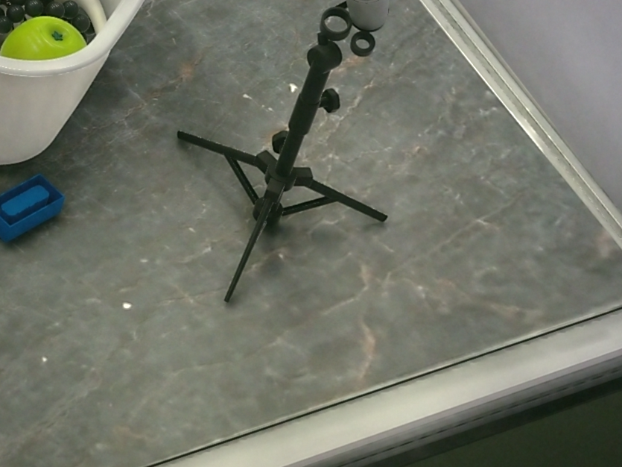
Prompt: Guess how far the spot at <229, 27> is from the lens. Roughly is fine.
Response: 3.1 meters

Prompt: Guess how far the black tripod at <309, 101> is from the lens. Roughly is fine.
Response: 2.9 meters

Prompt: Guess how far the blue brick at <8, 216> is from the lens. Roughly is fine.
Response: 2.9 meters

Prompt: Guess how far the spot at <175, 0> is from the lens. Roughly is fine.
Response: 3.1 meters

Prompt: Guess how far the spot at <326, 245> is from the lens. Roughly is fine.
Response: 3.0 meters

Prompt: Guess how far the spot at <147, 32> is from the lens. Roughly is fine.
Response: 3.1 meters

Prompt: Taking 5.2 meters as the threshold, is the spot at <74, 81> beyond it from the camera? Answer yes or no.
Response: No

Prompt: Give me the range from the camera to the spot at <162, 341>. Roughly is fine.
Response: 2.9 meters

